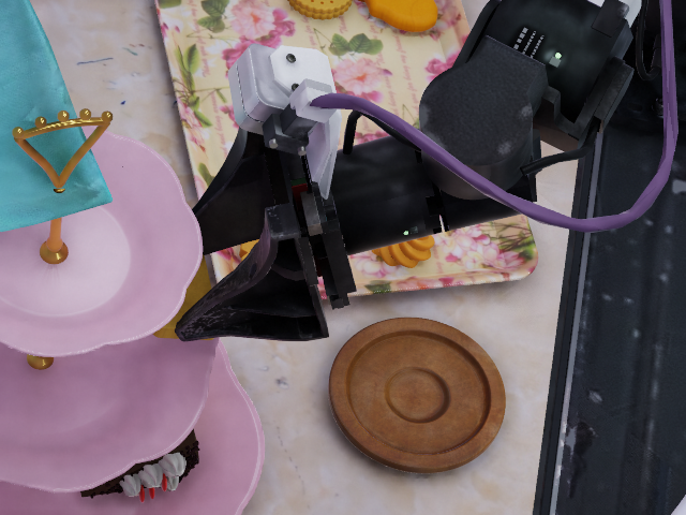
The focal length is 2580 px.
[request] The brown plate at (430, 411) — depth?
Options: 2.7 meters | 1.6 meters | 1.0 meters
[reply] 1.6 meters
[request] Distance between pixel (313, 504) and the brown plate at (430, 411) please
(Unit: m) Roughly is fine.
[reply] 0.1 meters
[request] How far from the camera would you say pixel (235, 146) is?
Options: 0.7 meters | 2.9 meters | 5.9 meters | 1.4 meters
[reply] 1.4 meters
